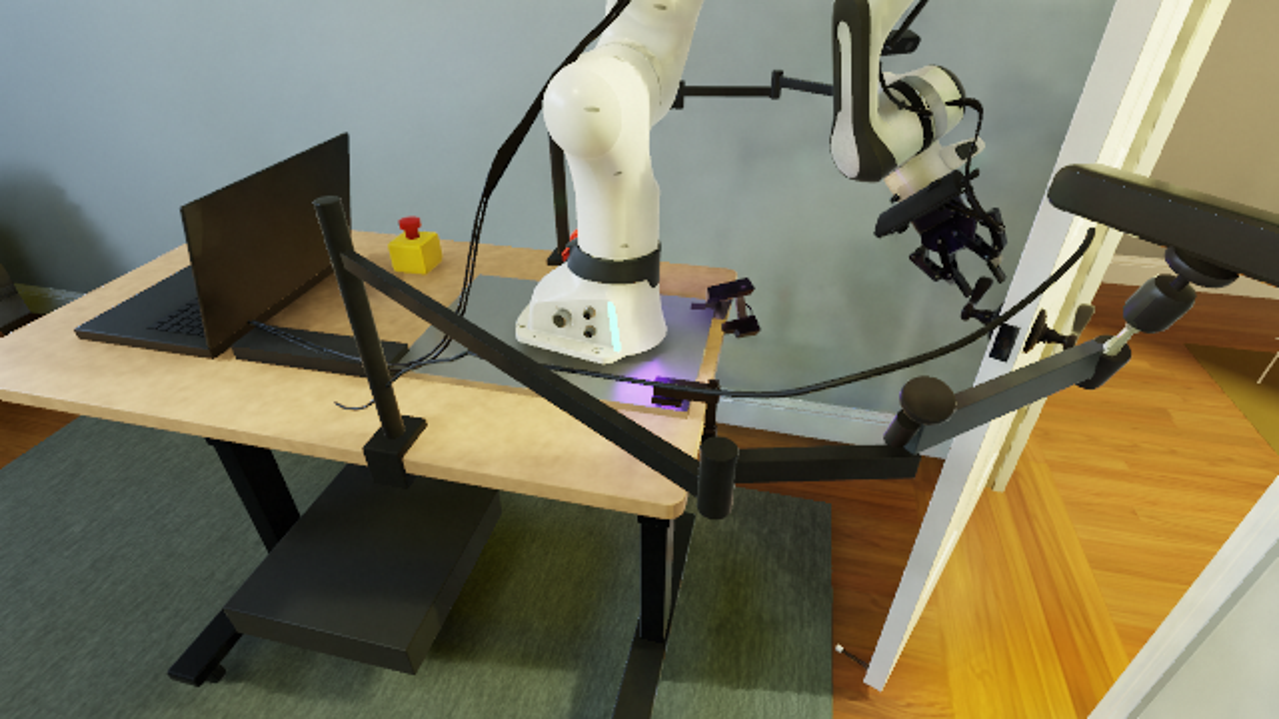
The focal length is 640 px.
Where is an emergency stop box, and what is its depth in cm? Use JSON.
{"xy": [418, 244], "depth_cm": 113.4}
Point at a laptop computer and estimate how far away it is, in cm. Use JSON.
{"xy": [228, 284], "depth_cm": 91.7}
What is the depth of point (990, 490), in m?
1.855
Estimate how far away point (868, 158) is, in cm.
83.0
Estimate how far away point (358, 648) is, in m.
1.262
